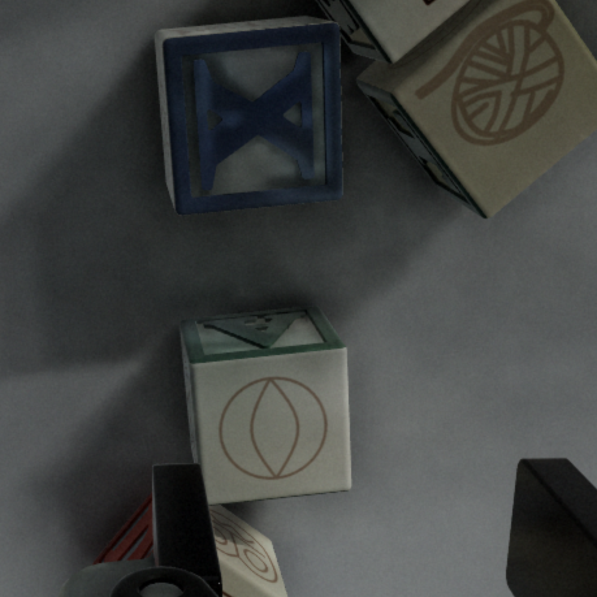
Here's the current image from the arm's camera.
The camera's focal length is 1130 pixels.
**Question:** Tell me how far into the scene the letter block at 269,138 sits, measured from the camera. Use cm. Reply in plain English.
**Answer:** The distance from the camera to the letter block at 269,138 comes out to 19.7 cm.

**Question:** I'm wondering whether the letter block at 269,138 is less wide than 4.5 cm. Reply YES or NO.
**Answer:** YES

